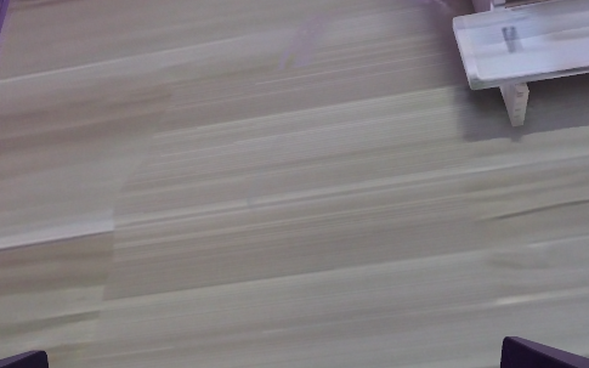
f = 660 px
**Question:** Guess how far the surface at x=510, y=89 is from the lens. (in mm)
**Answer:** 447 mm

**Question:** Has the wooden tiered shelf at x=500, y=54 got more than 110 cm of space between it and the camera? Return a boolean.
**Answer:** false

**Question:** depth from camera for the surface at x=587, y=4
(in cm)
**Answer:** 45.5 cm

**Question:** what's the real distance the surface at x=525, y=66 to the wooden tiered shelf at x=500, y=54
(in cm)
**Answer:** 1.9 cm

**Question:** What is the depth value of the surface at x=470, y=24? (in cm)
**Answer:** 46.3 cm

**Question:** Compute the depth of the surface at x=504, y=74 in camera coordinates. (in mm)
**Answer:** 431 mm

